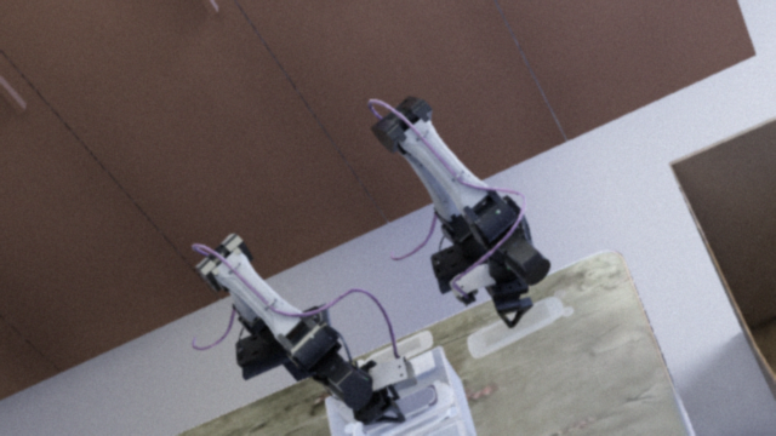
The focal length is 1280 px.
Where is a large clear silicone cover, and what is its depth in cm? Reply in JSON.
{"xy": [541, 316], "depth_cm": 244.6}
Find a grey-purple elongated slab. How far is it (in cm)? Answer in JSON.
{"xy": [420, 399], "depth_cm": 234.7}
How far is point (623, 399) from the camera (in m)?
2.24
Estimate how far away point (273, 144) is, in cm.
368.5
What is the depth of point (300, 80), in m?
3.55
